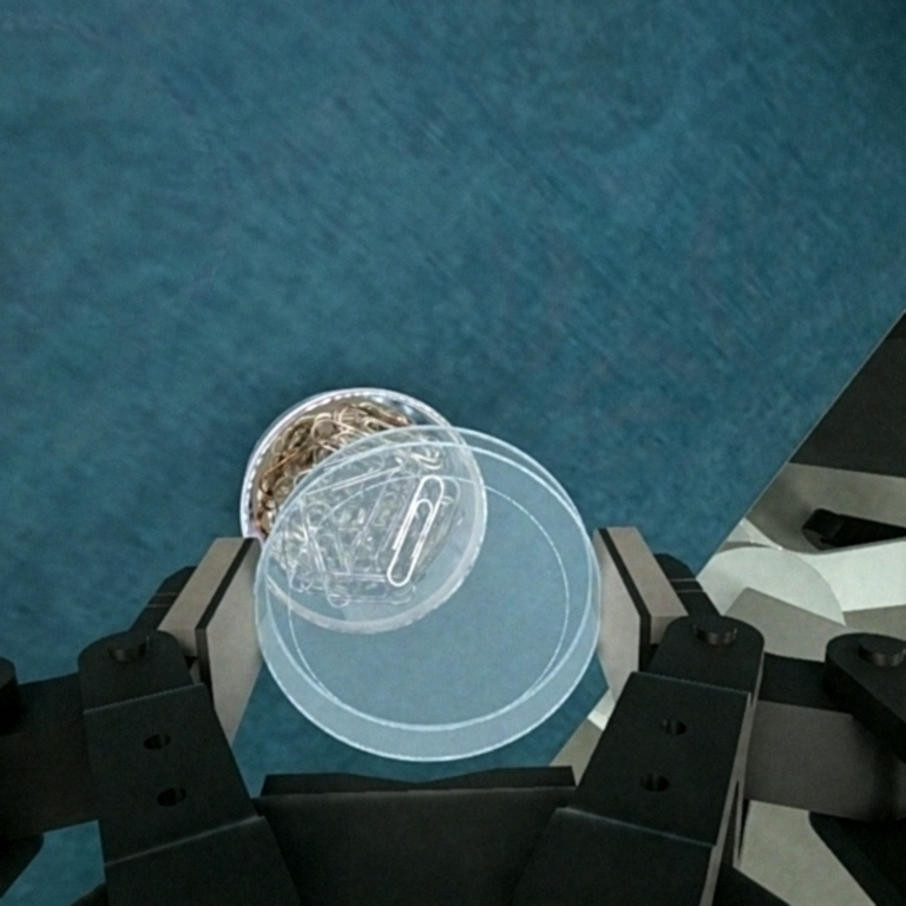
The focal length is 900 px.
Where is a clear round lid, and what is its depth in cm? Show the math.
Position in the image: (452, 596)
Opposite edges: (253, 592), (600, 592)
Apparent size = 600 − 253 = 347 px
Real size ≈ 5.8 cm
Depth = focal length × real size / apparent size = 900 × 5.8 / 347 = 15.0 cm
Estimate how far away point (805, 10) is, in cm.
26.4
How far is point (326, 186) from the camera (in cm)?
23.8
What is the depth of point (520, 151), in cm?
24.9
